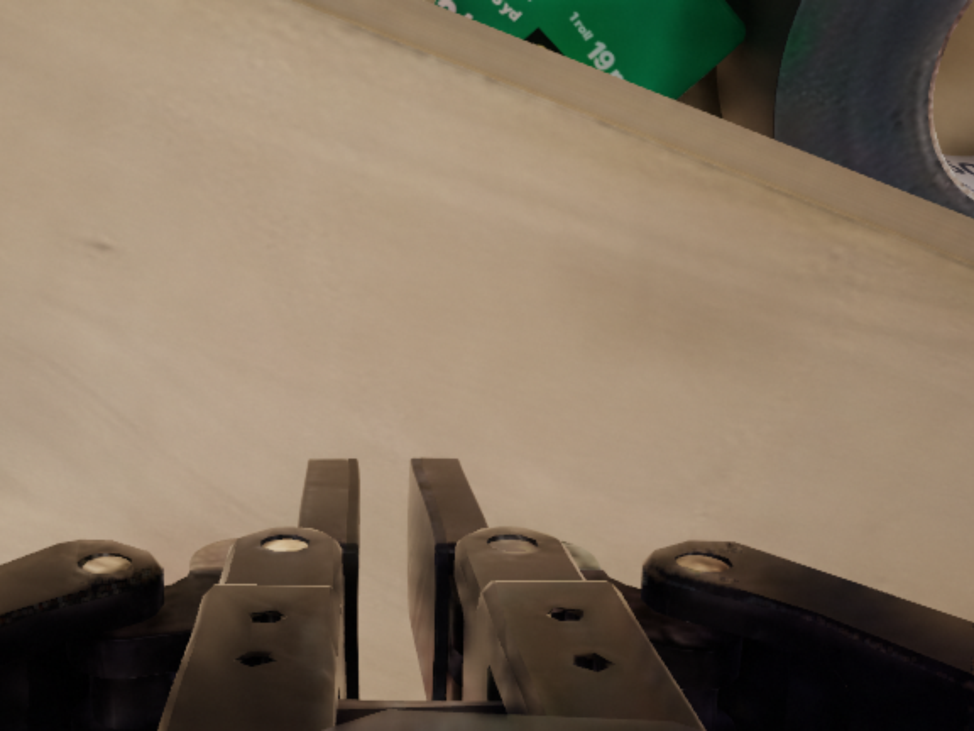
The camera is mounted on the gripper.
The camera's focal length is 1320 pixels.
How far in the gripper's pointing direction does point (x=826, y=342) lie beyond the fingertips? 5.9 centimetres
How far in the gripper's pointing direction does point (x=26, y=486) lie beyond the fingertips? 6.8 centimetres
Please report the up or down distance, in the wrist camera image, between the gripper's pointing line and point (x=826, y=342). up 1.5 centimetres
is it lined up with point (x=26, y=486) within 4.8 centimetres or not
Reply YES or NO. NO
Point (x=826, y=342) right of the gripper? Reply YES or NO. YES
